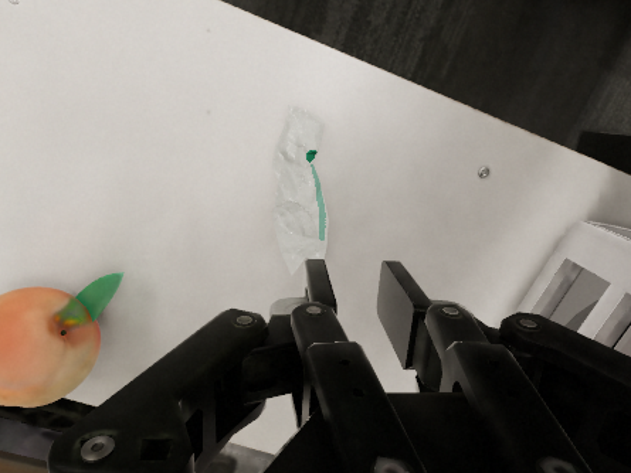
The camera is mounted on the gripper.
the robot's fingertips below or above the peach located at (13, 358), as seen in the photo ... above
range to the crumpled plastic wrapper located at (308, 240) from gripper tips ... 13.0 centimetres
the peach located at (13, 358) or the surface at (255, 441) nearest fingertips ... the peach located at (13, 358)
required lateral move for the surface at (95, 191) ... left
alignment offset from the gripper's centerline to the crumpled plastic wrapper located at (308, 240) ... left 0.4 centimetres, down 2.8 centimetres
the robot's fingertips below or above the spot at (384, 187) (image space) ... below
